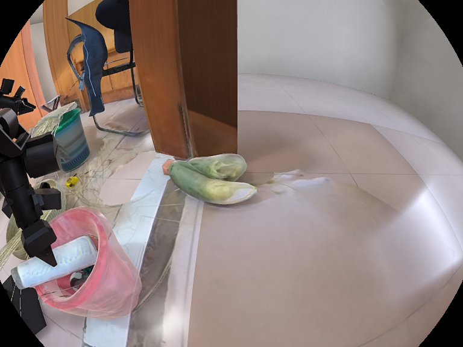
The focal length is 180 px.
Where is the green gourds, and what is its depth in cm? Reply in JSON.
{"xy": [219, 191], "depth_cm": 48.5}
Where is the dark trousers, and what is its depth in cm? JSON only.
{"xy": [91, 41], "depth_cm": 42.2}
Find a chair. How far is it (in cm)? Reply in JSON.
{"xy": [122, 35], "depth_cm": 53.9}
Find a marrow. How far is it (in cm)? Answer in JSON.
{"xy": [223, 168], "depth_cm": 51.3}
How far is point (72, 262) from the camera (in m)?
0.216
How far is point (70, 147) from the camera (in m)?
0.602
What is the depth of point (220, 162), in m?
0.524
